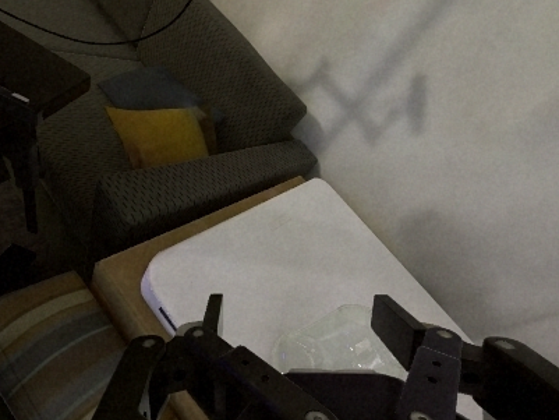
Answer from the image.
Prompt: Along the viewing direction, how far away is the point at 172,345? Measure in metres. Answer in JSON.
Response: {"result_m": 0.098}

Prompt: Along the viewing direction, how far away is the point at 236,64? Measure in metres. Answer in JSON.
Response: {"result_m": 0.864}

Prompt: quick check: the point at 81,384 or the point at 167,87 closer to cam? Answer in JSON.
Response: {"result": "point at 81,384"}

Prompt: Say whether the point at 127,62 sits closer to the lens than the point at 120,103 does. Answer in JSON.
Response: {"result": false}

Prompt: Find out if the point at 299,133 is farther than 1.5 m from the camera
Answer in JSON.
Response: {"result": false}

